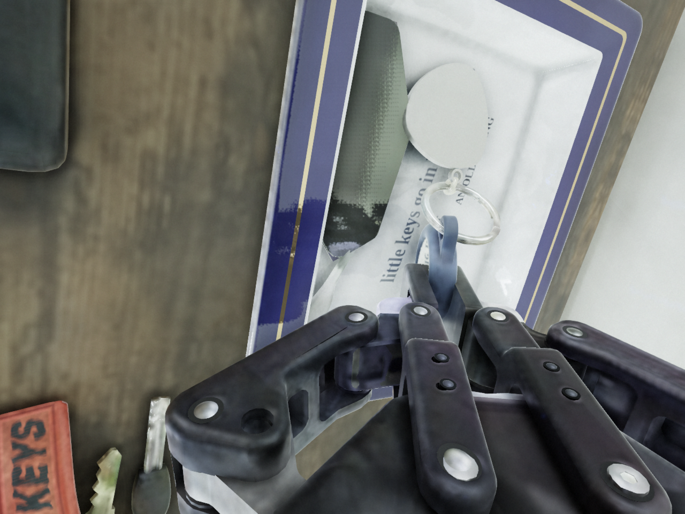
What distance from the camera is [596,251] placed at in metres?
0.253

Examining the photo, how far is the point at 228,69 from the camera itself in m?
0.122

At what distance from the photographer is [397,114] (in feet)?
0.469

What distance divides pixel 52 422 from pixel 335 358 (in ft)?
0.297

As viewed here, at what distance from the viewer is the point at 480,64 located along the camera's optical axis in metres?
0.158

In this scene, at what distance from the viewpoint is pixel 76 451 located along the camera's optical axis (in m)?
0.141

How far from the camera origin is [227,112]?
0.414ft

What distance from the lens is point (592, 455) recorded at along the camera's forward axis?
6.6cm

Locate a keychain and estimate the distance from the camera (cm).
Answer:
(454, 104), 15.2 cm

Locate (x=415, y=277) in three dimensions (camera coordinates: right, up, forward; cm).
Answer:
(2.5, -0.7, 14.5)

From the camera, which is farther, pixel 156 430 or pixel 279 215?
pixel 156 430

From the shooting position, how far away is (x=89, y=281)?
0.125 m

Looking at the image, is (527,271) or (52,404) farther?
(527,271)

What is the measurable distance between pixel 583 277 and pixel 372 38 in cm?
20.8

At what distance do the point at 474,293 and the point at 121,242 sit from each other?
112mm

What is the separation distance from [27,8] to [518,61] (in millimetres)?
160

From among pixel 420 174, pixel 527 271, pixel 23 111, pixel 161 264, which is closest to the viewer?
pixel 23 111

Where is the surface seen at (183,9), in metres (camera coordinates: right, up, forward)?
(-0.043, 0.067, 0.112)
